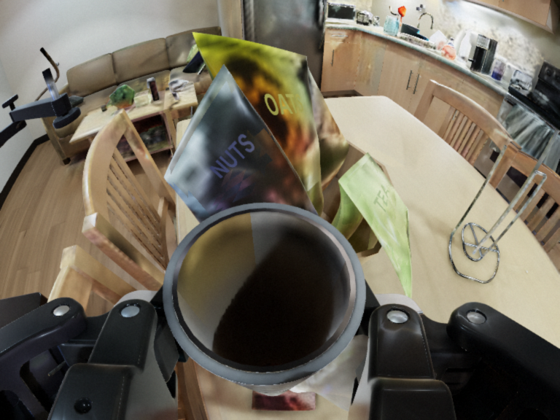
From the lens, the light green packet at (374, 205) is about 23.2 cm away.
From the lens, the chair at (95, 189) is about 36.4 cm away.
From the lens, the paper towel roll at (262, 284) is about 9.9 cm away.
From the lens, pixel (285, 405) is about 23.5 cm away.
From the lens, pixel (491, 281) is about 33.2 cm away.
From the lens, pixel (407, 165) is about 54.4 cm away.
